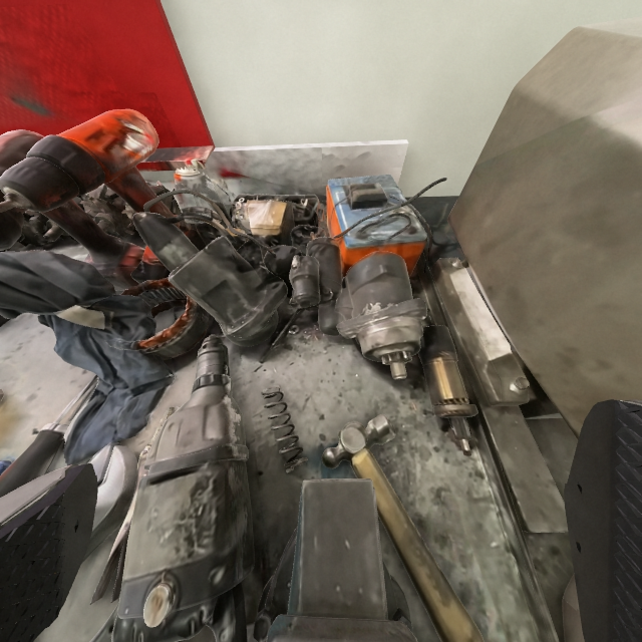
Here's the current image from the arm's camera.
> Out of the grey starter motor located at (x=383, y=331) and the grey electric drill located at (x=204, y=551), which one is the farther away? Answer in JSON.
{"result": "grey starter motor"}
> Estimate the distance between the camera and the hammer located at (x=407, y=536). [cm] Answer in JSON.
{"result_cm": 20.6}
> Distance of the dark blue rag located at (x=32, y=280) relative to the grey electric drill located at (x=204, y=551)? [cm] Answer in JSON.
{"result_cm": 30.8}
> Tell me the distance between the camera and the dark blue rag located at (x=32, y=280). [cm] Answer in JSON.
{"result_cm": 22.1}
